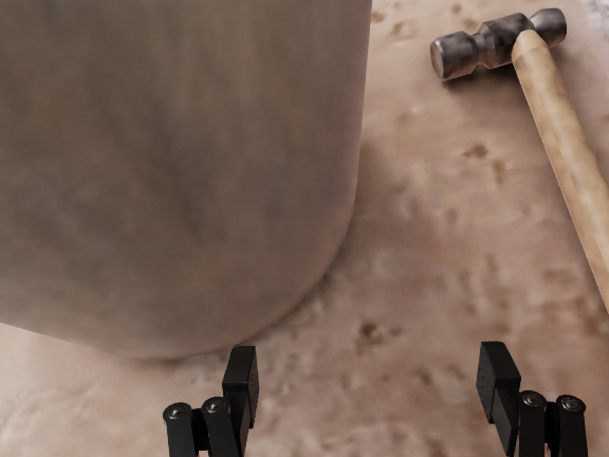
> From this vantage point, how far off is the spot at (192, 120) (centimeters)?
13.2 centimeters
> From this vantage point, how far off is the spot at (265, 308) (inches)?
11.8 inches
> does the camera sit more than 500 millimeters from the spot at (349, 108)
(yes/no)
No
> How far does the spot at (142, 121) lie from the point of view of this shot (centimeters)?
12.2 centimeters
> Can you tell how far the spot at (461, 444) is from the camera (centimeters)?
30.2 centimeters
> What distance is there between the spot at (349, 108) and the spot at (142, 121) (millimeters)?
111 millimeters
